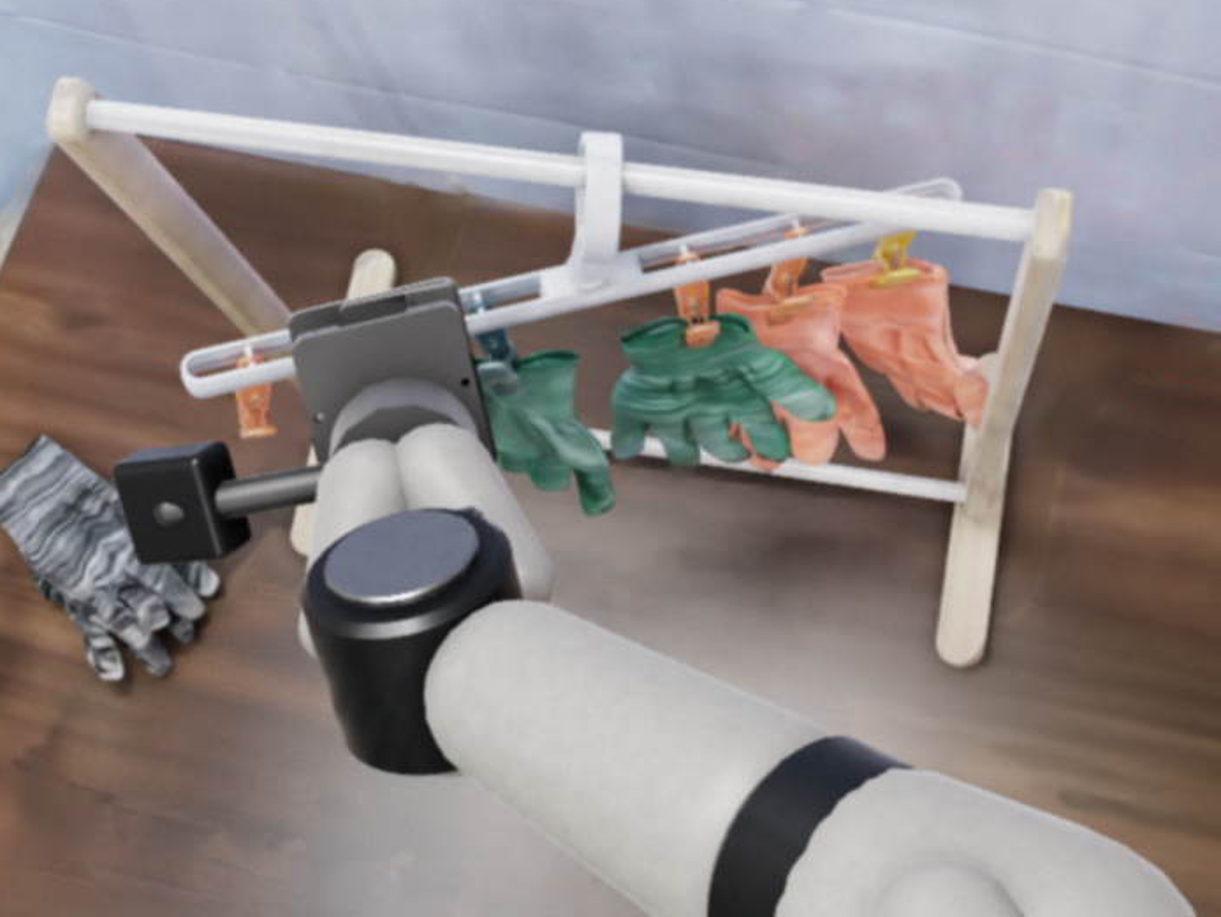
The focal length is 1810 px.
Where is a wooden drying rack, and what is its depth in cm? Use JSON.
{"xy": [1014, 366], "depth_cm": 84.6}
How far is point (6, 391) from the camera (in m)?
1.297
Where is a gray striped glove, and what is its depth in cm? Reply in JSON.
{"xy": [51, 520], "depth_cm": 121.2}
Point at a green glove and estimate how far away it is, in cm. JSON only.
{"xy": [643, 398], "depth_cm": 97.8}
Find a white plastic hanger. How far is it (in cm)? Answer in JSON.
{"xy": [600, 205], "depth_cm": 75.3}
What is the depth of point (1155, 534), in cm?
113.3
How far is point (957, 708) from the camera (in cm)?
110.9
